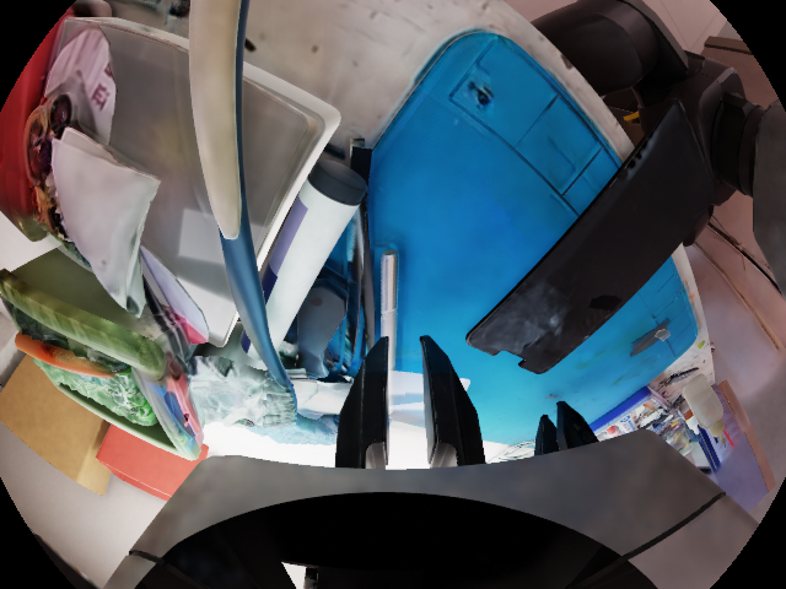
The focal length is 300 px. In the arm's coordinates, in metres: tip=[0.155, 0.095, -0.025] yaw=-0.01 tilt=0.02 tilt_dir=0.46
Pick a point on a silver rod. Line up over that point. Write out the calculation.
Silver rod: at (392, 317)
Going straight down, the gripper lands at: (403, 319)
Error right in the picture ≈ -0.005 m
Error up in the picture ≈ 0.007 m
Picture right, in the arm's axes = (cos(yaw), sin(yaw)) = (cos(-0.01), sin(-0.01)) = (1.000, -0.010)
Picture up, in the arm's axes = (-sin(yaw), cos(yaw)) = (0.010, 1.000)
Move = error right * picture right + error up * picture up = -0.005 * (1.000, -0.010) + 0.007 * (0.010, 1.000) = (-0.005, 0.007) m
Target = tip + move = (0.155, 0.095) + (-0.005, 0.007) = (0.150, 0.102) m
Length of the move = sqrt((-0.005)^2 + 0.007^2) = 0.009 m
Lined up before the move (within 0.02 m)? 0.009 < 0.02, so yes
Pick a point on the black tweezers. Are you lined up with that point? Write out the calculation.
Black tweezers: at (355, 282)
Going straight down, the gripper lands at: (403, 319)
Error right in the picture ≈ -0.019 m
Error up in the picture ≈ 0.025 m
Picture right, in the arm's axes = (cos(yaw), sin(yaw)) = (cos(-0.01), sin(-0.01)) = (1.000, -0.010)
Picture up, in the arm's axes = (-sin(yaw), cos(yaw)) = (0.010, 1.000)
Move = error right * picture right + error up * picture up = -0.019 * (1.000, -0.010) + 0.025 * (0.010, 1.000) = (-0.019, 0.025) m
Target = tip + move = (0.155, 0.095) + (-0.019, 0.025) = (0.136, 0.120) m
Length of the move = sqrt((-0.019)^2 + 0.025^2) = 0.031 m
Lined up (within 0.02 m)? 0.031 >= 0.02, so no
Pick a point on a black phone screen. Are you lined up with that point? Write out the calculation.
Black phone screen: at (603, 258)
Going straight down, the gripper lands at: (403, 319)
Error right in the picture ≈ 0.092 m
Error up in the picture ≈ 0.037 m
Picture right, in the arm's axes = (cos(yaw), sin(yaw)) = (cos(-0.01), sin(-0.01)) = (1.000, -0.010)
Picture up, in the arm's axes = (-sin(yaw), cos(yaw)) = (0.010, 1.000)
Move = error right * picture right + error up * picture up = 0.092 * (1.000, -0.010) + 0.037 * (0.010, 1.000) = (0.092, 0.036) m
Target = tip + move = (0.155, 0.095) + (0.092, 0.036) = (0.247, 0.131) m
Length of the move = sqrt(0.092^2 + 0.036^2) = 0.099 m
Lined up (within 0.02 m)? 0.099 >= 0.02, so no
